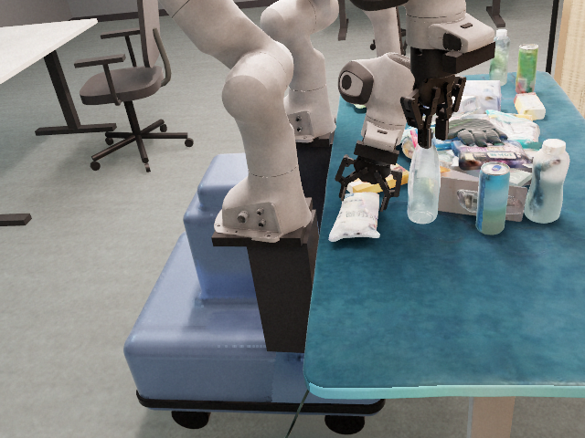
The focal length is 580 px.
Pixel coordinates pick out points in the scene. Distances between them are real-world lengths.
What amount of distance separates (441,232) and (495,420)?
401 mm

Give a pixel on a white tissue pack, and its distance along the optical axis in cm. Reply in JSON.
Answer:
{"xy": [356, 224], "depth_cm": 122.9}

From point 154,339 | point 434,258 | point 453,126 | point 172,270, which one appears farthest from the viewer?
point 172,270

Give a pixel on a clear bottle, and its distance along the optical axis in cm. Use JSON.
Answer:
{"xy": [430, 181], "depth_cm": 120.9}

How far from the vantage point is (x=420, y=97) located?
2.990 feet

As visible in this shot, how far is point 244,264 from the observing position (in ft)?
5.17

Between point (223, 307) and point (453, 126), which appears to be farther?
point (223, 307)

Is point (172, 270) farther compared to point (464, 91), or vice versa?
point (172, 270)

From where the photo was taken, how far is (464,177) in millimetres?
1326

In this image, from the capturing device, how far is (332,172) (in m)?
1.53

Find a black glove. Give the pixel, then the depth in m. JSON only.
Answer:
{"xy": [477, 137], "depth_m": 1.321}

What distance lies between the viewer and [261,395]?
1.59 m

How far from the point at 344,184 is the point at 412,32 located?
484 millimetres

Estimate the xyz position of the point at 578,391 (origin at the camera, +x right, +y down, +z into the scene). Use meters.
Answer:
(0.431, 0.260, 0.869)

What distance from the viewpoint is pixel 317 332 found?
102.4cm

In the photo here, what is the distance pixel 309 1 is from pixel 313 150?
41.3cm

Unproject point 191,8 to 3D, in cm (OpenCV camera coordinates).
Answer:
(-18.4, -38.3, 104.6)

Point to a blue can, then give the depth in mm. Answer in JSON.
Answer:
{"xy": [493, 222], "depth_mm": 1185}

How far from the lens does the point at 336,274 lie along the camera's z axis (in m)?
1.16

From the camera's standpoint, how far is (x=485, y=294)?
1.06m

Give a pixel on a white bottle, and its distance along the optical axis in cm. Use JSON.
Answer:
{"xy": [549, 181], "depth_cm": 116.3}

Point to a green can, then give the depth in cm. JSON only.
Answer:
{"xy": [524, 63], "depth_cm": 175.6}

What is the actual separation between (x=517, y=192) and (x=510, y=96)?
2.383 feet
